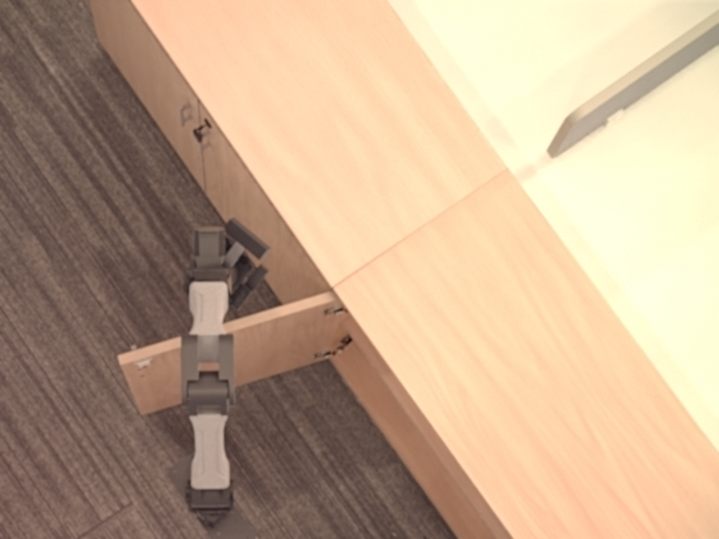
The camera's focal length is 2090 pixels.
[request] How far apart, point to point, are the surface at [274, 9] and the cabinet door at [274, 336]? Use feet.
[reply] About 2.1 feet
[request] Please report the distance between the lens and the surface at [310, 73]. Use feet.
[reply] About 13.1 feet
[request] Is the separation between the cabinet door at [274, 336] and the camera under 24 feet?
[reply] Yes
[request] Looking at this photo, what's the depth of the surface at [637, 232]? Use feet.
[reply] About 13.6 feet
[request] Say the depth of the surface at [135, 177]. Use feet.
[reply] About 15.9 feet
